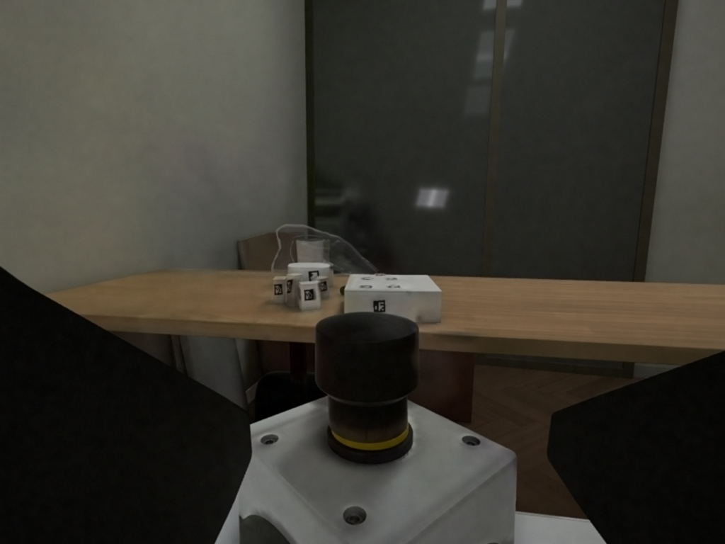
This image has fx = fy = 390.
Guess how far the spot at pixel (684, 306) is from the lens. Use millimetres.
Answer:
~780 millimetres
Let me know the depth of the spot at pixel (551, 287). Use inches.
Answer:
~37.9 inches
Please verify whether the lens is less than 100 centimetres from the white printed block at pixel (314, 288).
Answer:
yes
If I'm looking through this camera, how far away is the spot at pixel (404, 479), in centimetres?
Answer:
~12.4 centimetres
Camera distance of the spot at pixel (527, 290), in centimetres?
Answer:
~93.4 centimetres
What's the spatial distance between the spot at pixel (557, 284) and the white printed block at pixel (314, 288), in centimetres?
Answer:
~65.5 centimetres
